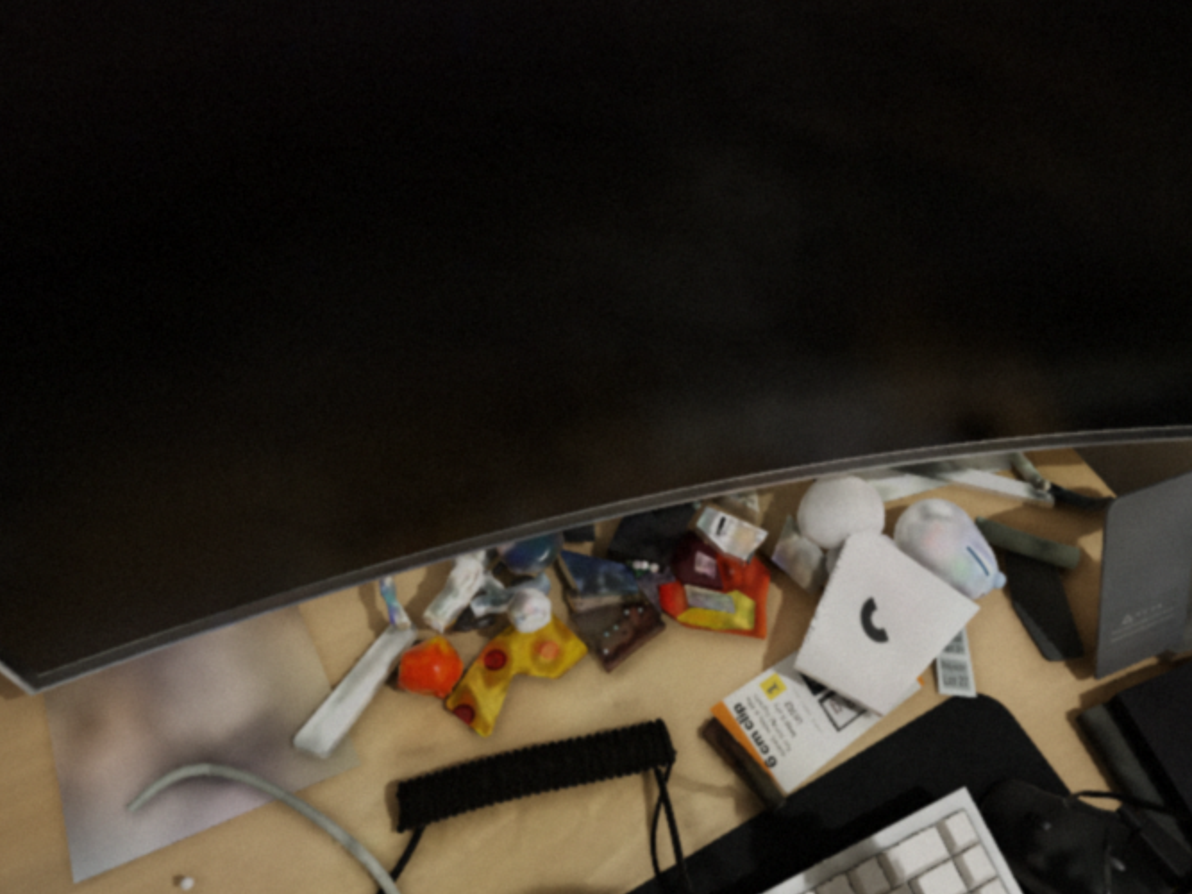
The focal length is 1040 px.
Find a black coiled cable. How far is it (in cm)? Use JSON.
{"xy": [438, 794], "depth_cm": 57.0}
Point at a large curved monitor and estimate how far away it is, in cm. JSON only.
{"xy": [193, 133], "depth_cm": 32.1}
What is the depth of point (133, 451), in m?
0.417
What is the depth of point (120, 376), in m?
0.385
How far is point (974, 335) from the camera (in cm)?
54.6
